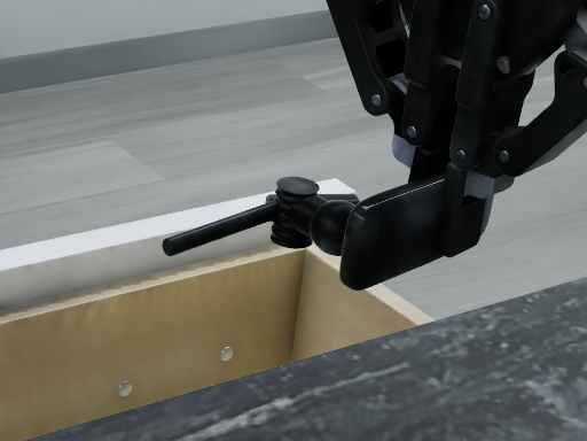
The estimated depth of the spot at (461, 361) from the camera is 79.1 cm.
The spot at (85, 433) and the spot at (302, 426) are 8.3 cm apart.
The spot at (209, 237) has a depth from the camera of 71.1 cm.
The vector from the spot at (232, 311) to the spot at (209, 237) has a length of 30.3 cm.
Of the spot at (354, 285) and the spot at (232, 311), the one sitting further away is the spot at (232, 311).
